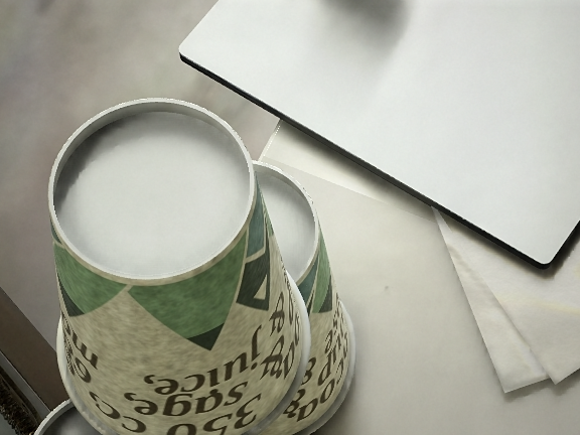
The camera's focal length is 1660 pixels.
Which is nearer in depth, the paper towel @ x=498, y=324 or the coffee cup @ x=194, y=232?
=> The coffee cup.
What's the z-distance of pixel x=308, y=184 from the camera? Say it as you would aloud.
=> Seven hundred forty-five millimetres.
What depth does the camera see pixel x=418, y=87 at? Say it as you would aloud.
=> Seven hundred fifty-eight millimetres.
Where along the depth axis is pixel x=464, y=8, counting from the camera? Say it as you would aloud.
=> Seven hundred seventy-seven millimetres.
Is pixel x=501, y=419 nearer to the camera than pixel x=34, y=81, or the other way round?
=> Pixel x=501, y=419.
